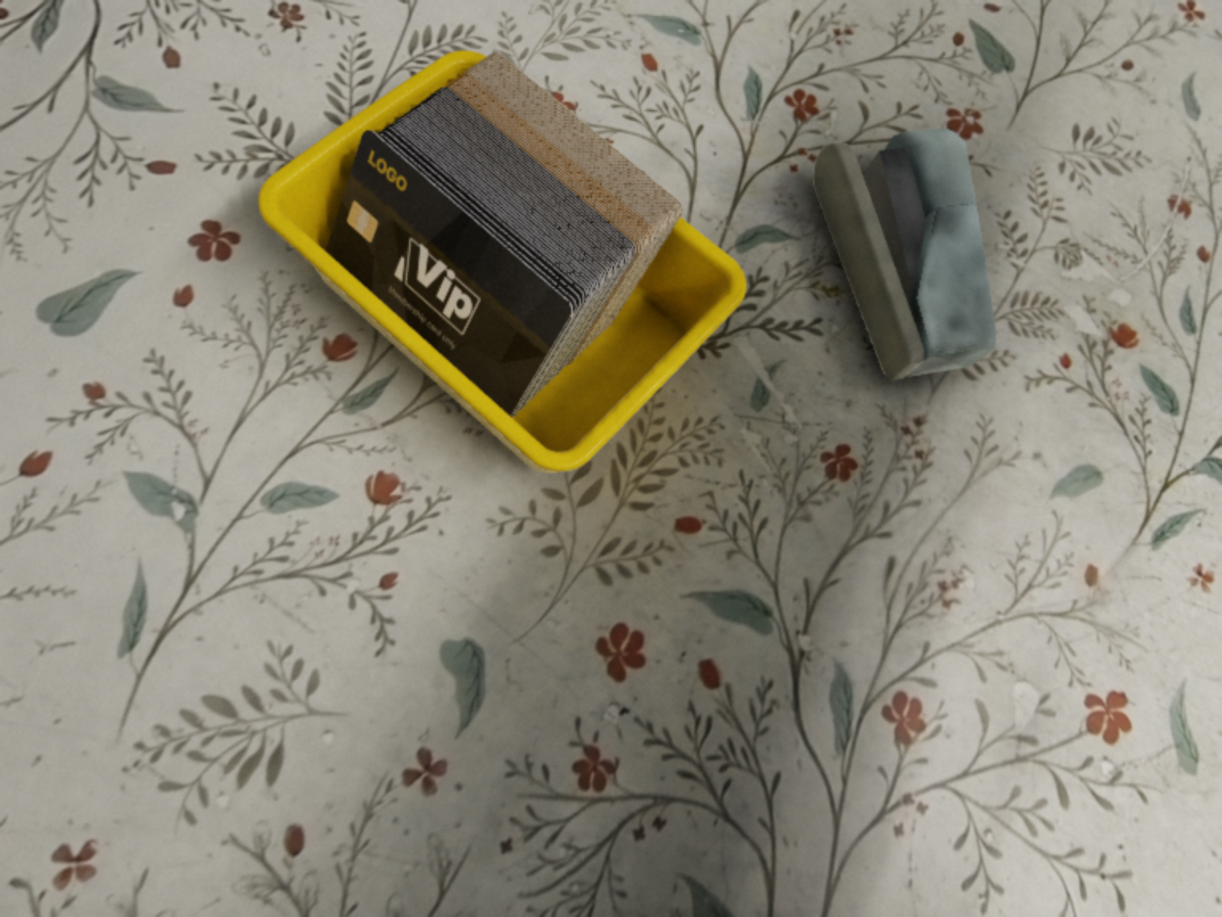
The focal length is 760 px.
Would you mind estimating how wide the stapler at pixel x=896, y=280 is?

5.1 cm

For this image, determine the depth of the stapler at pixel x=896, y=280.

27.8 cm

